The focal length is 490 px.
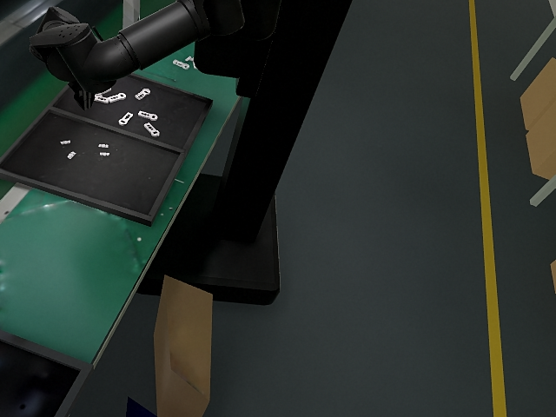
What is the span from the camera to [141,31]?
3.165 feet

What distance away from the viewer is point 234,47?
1.281 m

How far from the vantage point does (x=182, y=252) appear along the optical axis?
1865 mm

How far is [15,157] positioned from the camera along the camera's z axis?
1293mm

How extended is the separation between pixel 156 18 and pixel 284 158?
72.8 centimetres

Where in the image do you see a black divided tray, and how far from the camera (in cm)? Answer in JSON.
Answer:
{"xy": [126, 168], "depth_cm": 136.5}

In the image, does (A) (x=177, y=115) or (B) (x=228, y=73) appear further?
(A) (x=177, y=115)

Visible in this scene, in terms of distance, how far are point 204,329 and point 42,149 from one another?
68.3 centimetres

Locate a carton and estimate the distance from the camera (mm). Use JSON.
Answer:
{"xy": [175, 327], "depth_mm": 1440}

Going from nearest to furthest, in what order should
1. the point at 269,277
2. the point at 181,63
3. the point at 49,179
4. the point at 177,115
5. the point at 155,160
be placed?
the point at 49,179, the point at 155,160, the point at 177,115, the point at 181,63, the point at 269,277

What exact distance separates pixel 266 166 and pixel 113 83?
2.305 feet

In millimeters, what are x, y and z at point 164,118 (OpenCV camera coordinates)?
(-355, -281, 1532)

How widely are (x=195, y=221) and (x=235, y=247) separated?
0.195m

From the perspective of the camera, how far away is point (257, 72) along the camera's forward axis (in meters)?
1.335

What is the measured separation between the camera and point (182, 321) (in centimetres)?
145.7

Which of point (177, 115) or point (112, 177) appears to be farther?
point (177, 115)

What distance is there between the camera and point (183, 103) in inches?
62.99

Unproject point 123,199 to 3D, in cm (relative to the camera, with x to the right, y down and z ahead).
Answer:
(-40.8, -2.4, 129.4)

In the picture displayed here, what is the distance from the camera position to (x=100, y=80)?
0.992 metres
